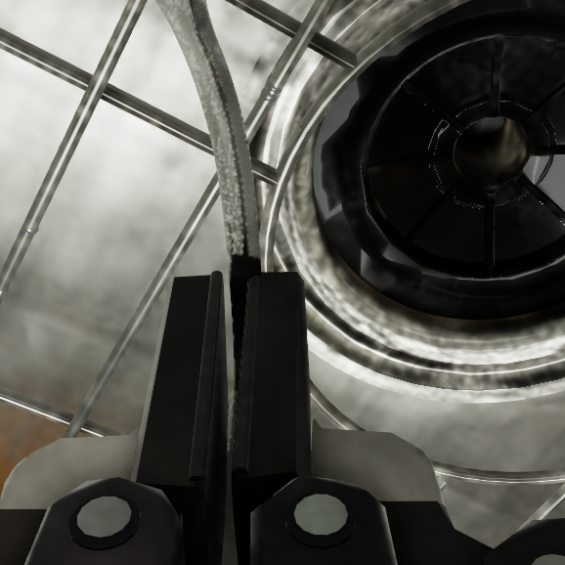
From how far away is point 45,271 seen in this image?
20.7 cm

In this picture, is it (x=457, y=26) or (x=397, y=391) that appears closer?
(x=457, y=26)

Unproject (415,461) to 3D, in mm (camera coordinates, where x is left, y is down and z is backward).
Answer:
(-13, 17, -85)

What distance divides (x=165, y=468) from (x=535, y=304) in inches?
6.43

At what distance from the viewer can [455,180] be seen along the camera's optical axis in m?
0.216

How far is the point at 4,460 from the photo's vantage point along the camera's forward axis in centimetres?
23.8

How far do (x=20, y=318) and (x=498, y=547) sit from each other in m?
0.166

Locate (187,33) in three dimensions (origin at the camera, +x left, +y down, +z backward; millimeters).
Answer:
(10, -25, -88)

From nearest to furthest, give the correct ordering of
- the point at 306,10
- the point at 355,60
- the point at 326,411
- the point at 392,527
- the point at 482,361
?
the point at 392,527, the point at 355,60, the point at 306,10, the point at 326,411, the point at 482,361

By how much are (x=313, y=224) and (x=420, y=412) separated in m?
0.062

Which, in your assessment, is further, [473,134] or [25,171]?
[473,134]

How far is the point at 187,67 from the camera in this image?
0.181 meters

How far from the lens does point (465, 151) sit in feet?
0.759

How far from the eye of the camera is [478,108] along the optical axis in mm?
205

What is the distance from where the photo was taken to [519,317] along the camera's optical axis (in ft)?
0.746

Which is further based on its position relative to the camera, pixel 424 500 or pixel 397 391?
pixel 397 391

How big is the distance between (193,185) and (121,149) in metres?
0.017

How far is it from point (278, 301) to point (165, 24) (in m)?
0.093

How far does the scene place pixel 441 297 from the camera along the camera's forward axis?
225mm

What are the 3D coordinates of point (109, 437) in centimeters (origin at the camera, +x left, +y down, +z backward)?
(1.7, 1.5, -8.9)

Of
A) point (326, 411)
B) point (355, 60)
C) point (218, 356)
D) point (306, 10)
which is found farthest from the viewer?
point (326, 411)

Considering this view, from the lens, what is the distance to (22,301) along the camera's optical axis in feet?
0.695
